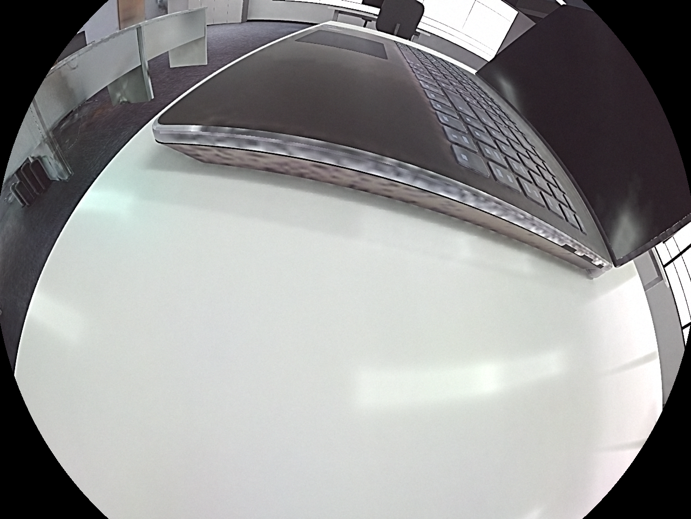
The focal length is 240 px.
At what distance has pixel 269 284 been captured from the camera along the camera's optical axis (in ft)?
0.193

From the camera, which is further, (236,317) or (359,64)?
(359,64)

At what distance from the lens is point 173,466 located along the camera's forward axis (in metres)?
0.030

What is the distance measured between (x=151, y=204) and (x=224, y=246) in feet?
0.114

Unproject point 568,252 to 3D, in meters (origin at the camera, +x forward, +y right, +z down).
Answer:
(0.086, 0.114, -0.004)

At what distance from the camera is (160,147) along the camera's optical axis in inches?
2.93

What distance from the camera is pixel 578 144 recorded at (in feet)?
0.406

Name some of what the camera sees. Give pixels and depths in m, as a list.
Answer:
- dark grey laptop (532, 146): 0.131 m

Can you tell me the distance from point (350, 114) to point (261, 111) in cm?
3.0

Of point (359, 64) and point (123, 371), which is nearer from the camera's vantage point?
point (123, 371)

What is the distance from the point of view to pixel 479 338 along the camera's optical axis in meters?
0.064

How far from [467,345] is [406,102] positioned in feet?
0.343

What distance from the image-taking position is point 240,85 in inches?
2.93

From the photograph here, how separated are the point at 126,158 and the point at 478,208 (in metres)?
0.145

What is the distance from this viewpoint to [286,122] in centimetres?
6.4

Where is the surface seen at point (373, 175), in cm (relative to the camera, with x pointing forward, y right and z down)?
(6.9, 0.8, -2.5)

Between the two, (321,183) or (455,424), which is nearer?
(455,424)

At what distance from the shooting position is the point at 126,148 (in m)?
0.071
